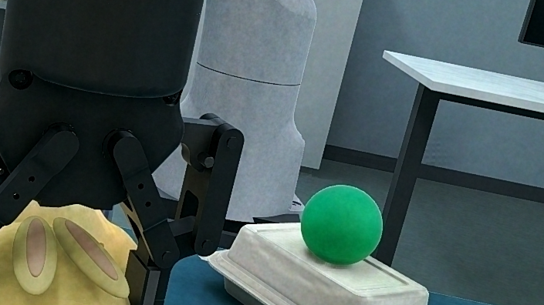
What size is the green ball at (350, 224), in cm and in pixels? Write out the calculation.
Actual size ≈ 6.1 cm
Edges: (301, 224), (382, 224)
Size in the image = 382 - 301 = 81 px
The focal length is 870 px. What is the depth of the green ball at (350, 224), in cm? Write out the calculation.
Distance = focal length × actual size / size in the image = 870 × 6.1 / 81 = 65.5 cm
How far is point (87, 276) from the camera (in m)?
0.357
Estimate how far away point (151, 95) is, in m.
0.323
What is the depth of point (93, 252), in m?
0.367
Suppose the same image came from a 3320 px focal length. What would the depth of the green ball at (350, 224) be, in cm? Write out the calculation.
Distance = focal length × actual size / size in the image = 3320 × 6.1 / 81 = 250.0 cm
